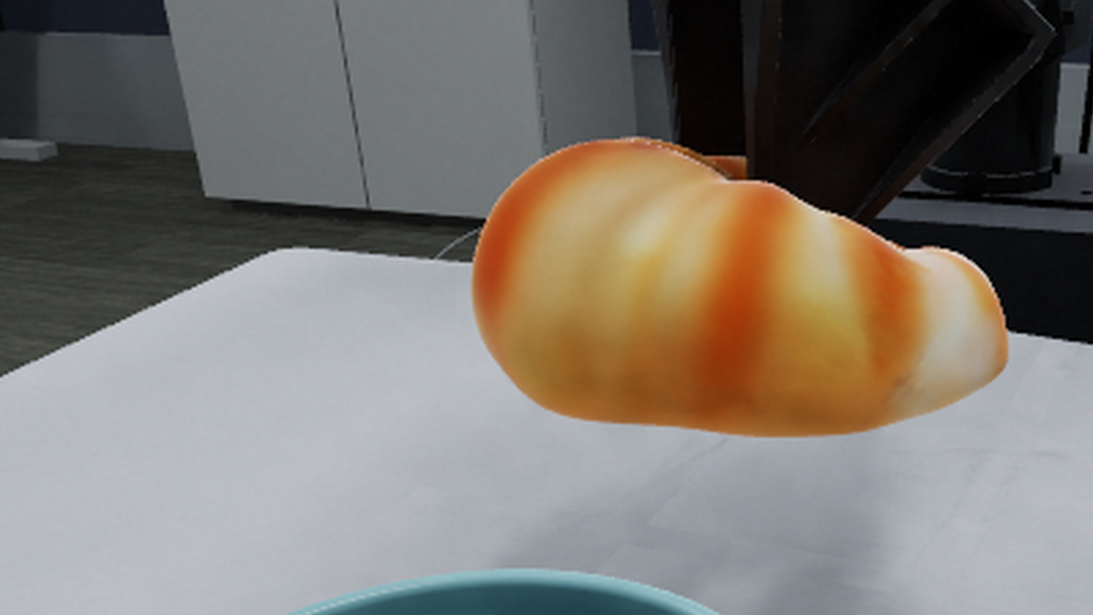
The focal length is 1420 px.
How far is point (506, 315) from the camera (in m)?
0.267
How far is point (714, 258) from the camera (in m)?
0.254
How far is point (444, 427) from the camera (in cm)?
45.8
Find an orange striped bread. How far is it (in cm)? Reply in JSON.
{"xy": [665, 277], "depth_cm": 25.6}
